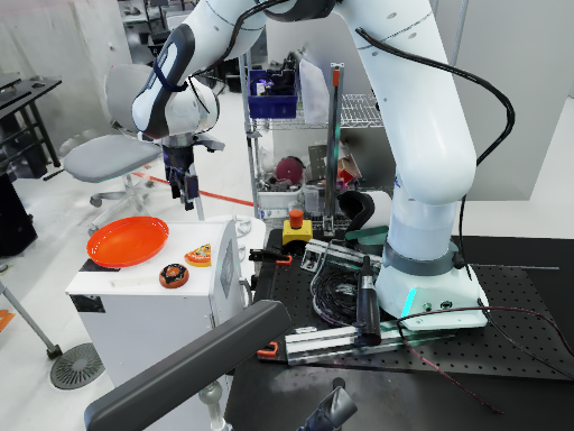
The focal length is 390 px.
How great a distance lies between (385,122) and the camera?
0.60m

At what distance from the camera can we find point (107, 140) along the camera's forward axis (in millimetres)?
2413

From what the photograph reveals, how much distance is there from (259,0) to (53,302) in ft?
6.25

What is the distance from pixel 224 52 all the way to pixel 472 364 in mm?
720

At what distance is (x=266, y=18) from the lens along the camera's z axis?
2.122 ft

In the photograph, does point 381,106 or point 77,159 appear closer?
point 381,106

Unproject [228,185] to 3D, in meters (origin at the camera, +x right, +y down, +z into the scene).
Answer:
(-0.419, -0.212, 2.792)

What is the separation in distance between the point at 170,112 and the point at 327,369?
0.58m

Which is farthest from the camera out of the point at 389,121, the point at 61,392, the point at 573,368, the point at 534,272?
the point at 61,392

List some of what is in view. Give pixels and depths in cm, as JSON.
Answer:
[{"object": "white panel", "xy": [224, 263], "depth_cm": 85.8}, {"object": "black cylinder", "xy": [367, 315], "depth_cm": 74.1}, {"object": "yellow emergency stop box", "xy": [296, 234], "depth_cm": 100.5}, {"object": "grey office chair", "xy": [90, 165], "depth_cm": 211.9}, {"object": "orange pizza slice toy", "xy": [204, 258], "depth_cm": 84.0}, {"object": "brown donut toy", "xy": [175, 280], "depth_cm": 77.9}]

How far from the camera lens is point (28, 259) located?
218.8 cm

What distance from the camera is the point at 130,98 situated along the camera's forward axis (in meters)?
2.21

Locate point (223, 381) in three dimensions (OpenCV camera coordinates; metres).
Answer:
(-0.150, 0.391, 0.928)

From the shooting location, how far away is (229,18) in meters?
0.62

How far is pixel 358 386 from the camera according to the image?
0.72 metres

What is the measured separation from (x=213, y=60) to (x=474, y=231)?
200.3 cm

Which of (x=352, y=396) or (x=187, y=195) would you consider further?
(x=187, y=195)

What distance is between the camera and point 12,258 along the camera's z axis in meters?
2.20
